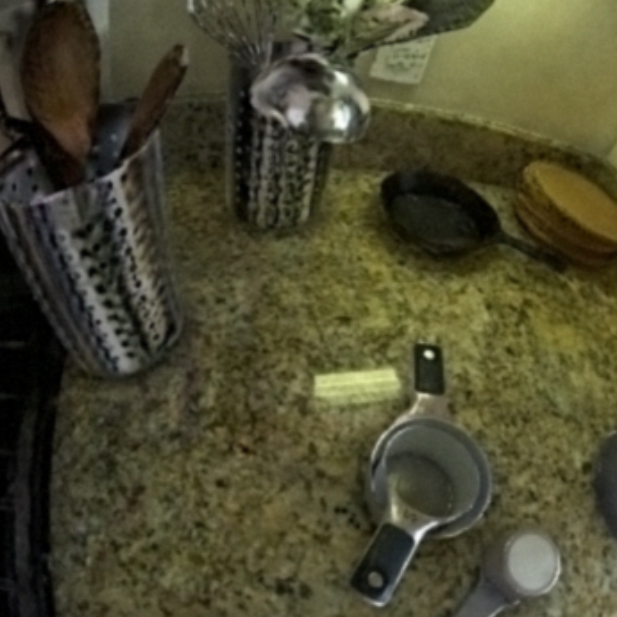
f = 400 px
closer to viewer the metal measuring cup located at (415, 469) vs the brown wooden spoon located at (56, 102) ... brown wooden spoon
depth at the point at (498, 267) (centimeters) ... 44.8
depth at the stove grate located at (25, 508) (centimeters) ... 22.1
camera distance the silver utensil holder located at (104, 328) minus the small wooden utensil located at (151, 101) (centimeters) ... 5.6
